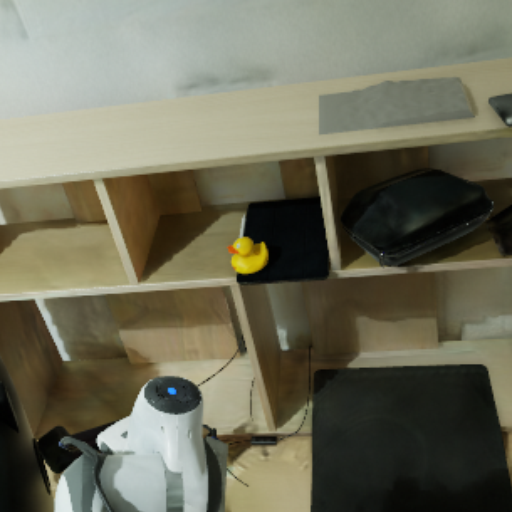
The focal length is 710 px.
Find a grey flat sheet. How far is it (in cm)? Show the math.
Location: (403, 96)
Edge pixels: (319, 111), (466, 95)
Apparent span = √((466 - 319)² + (111 - 95)²) = 148 px
True span ≈ 25.2 cm
Distance = focal length · true span / apparent span = 710 · 25.2 / 148 = 120.9 cm
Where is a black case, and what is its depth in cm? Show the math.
Location: (380, 222)
Edge pixels: (352, 239), (476, 184)
Apparent span = √((476 - 352)² + (239 - 184)²) = 136 px
True span ≈ 24.4 cm
Distance = focal length · true span / apparent span = 710 · 24.4 / 136 = 127.4 cm
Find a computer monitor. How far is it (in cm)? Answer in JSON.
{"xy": [20, 504], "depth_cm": 105.4}
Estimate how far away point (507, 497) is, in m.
1.412
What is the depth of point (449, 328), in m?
1.776
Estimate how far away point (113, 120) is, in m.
1.414
